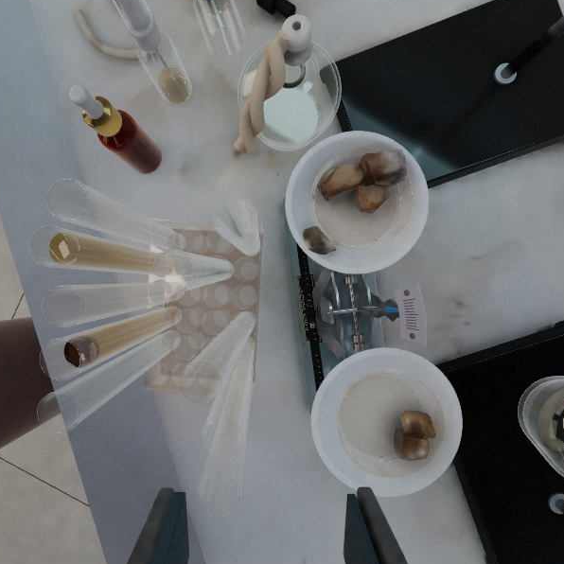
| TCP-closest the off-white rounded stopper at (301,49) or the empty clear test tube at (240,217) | empty clear test tube |
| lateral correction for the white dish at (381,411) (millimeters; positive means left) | -69 |
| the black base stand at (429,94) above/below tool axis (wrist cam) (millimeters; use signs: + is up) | 180 |
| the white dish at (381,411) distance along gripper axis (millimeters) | 94 |
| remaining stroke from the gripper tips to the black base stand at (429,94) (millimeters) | 219 |
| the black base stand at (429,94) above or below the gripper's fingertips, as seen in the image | above |
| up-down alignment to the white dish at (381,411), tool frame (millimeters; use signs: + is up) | -29 |
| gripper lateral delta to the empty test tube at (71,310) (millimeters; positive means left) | 85 |
